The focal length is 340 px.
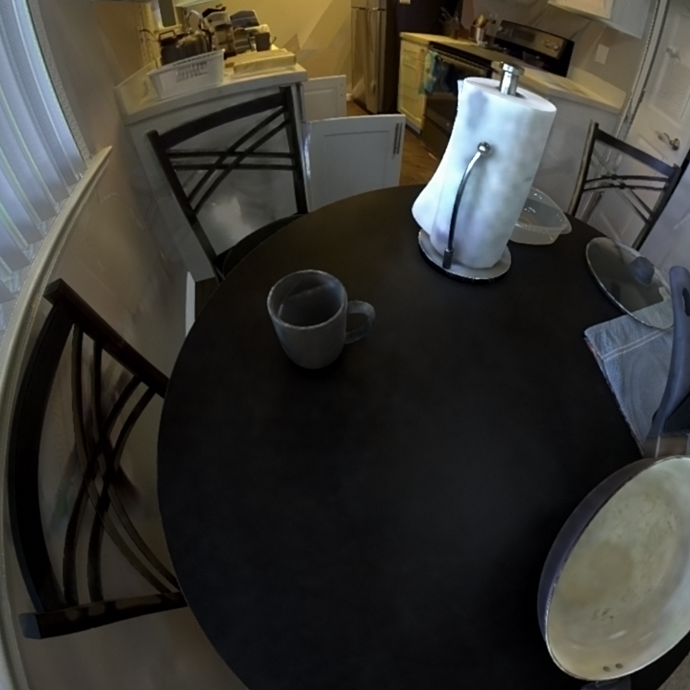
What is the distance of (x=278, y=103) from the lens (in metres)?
0.860

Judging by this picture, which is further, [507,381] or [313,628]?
[507,381]

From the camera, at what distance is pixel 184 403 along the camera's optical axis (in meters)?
0.417

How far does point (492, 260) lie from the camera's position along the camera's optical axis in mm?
513

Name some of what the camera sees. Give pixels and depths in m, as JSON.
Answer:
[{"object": "lid", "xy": [622, 271], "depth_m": 0.518}, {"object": "grey mug", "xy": [308, 308], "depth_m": 0.445}, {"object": "paper towel holder", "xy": [441, 263], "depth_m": 0.528}, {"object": "chair", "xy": [284, 95], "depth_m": 0.836}, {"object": "cookware", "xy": [642, 584], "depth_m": 0.224}]

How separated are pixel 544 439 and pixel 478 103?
43.5 centimetres

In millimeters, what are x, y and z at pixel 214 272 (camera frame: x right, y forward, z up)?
(-437, 1067, 245)

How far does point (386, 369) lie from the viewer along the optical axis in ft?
1.448

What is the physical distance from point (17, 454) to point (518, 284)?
2.548ft

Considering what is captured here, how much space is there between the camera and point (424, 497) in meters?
0.350

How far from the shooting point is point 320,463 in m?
0.375

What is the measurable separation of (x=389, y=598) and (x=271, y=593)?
12.6 centimetres

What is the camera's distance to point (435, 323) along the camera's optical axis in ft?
1.580

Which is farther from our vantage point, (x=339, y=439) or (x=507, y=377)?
(x=507, y=377)

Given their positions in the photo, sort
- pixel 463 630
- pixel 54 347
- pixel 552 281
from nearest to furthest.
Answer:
pixel 463 630 < pixel 54 347 < pixel 552 281

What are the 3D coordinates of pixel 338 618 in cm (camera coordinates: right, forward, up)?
(-0.7, 27.6, -28.7)

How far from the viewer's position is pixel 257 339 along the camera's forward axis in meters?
0.471

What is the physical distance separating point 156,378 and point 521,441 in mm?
608
